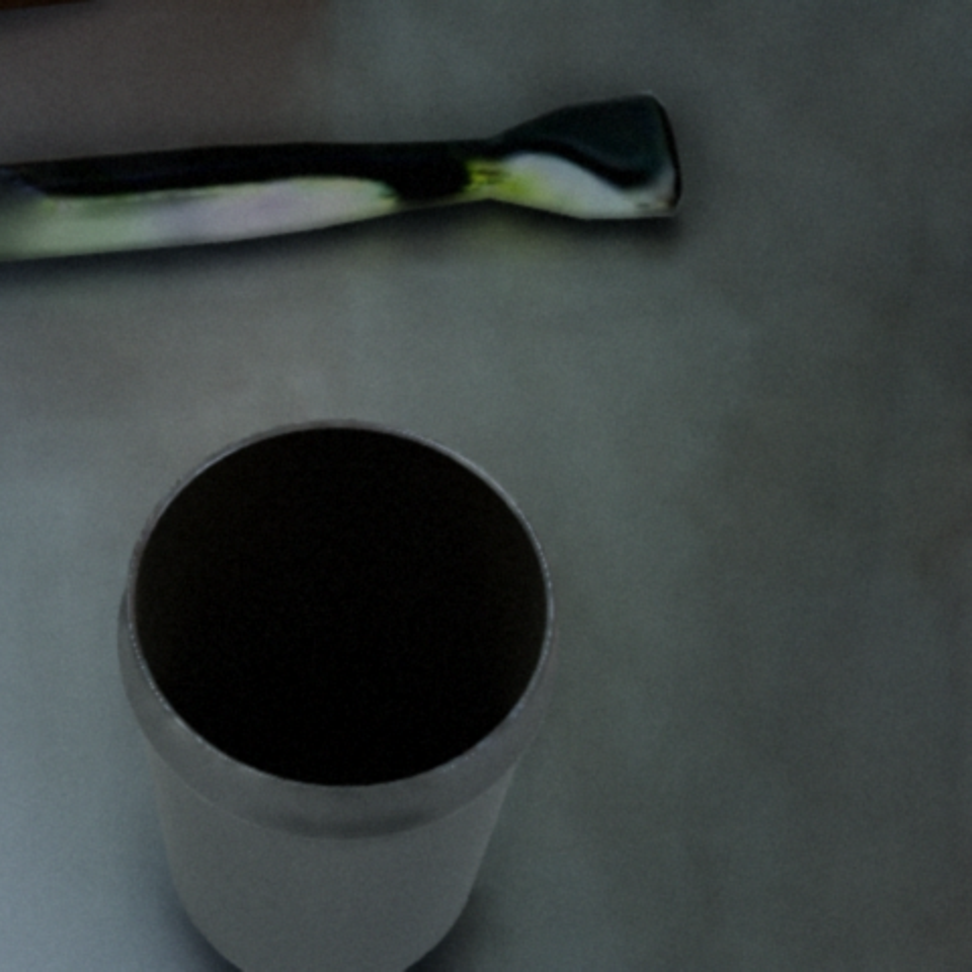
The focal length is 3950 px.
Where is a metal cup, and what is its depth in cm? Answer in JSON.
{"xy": [290, 683], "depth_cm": 56.5}
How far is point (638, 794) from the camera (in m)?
0.578
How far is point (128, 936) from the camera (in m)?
0.564
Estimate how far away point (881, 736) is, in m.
0.585
